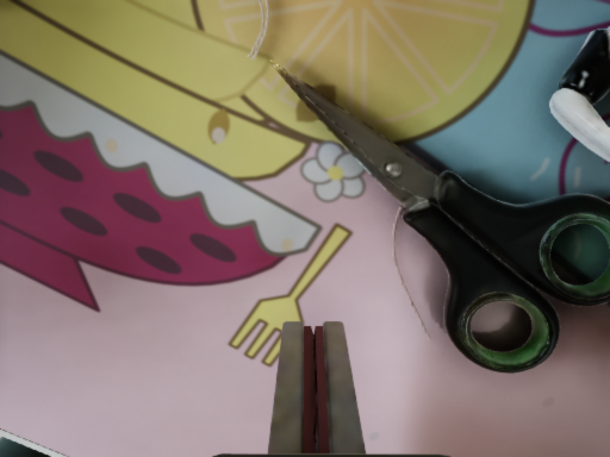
direct distance point (95,18)–the black scissors @ (474,270): 13.4cm.
point (92,293) range from camera: 14.8cm.
estimated depth of the black scissors @ (474,270): 13.0cm.
depth to point (576,365): 14.8cm.
